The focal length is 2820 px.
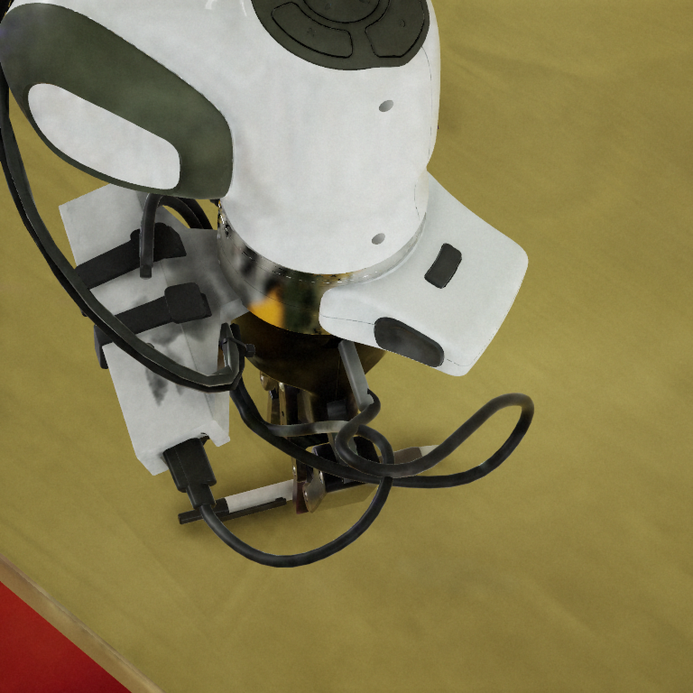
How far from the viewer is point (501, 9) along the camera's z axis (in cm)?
155.0

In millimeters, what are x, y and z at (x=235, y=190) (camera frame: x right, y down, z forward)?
(-45, -63, 1136)

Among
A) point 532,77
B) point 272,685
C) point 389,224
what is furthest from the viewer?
point 532,77

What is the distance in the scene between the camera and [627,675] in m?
1.322

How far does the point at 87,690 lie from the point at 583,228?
0.805 metres

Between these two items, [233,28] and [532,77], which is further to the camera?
[532,77]

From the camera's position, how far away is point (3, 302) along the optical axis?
1.427m

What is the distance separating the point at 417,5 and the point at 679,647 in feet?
1.296

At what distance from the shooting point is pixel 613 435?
4.582 ft

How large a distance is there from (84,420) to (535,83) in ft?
1.052

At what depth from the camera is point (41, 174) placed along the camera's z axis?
1.473 metres

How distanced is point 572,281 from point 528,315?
32mm

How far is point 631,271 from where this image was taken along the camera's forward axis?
1454 millimetres

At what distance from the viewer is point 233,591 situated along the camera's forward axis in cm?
133.9

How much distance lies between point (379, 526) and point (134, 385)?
0.224 metres

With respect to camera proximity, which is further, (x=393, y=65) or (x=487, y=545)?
(x=487, y=545)

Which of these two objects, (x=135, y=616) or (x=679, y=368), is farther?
(x=679, y=368)

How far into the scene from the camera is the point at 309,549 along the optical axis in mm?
1353

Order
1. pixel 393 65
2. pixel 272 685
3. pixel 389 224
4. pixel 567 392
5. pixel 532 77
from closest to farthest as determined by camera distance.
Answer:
pixel 393 65, pixel 389 224, pixel 272 685, pixel 567 392, pixel 532 77

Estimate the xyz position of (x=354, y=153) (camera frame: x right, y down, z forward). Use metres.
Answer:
(0.003, -0.074, 1.087)

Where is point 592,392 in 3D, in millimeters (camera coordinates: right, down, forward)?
(123, 23, 1410)

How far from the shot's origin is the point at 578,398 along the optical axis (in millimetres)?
1408

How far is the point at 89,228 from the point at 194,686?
23.1cm
